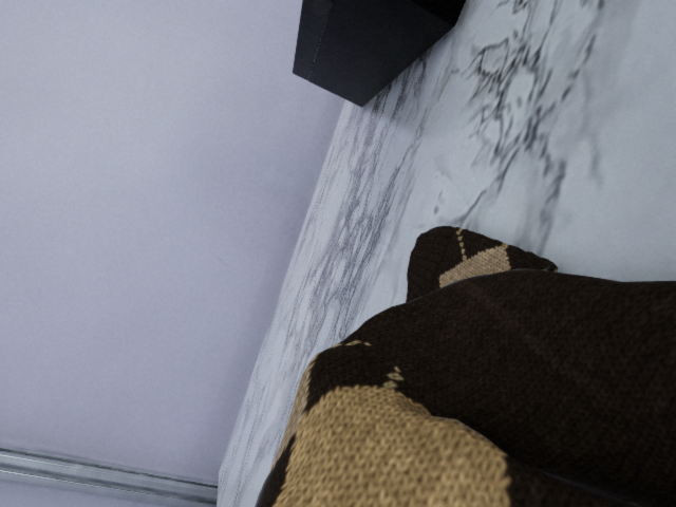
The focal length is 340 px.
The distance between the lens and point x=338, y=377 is 6 centimetres.
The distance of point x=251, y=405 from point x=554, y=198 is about 45 centimetres.
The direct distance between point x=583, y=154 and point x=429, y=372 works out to 7 centimetres.
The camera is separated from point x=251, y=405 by 45 centimetres.
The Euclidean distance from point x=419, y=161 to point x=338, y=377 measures 16 centimetres.
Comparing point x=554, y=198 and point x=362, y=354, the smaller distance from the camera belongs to point x=362, y=354.
